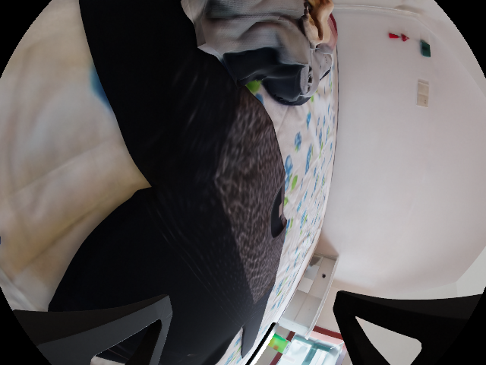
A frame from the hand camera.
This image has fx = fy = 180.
required lateral move for the grey garment at column 268, row 42: Right.
the black phone at column 272, row 328 gripper-relative location: Right by 5 centimetres, down by 23 centimetres and forward by 20 centimetres.
the spot at pixel column 229, row 218 relative offset (hand frame): Left by 2 centimetres, up by 1 centimetre and forward by 18 centimetres.
the spot at pixel column 137, row 276 side relative to gripper (left/right): Left.
gripper advance to level with the grey garment at column 268, row 42: 10 centimetres.
tool tip to the spot at pixel column 143, row 296: 14 centimetres.
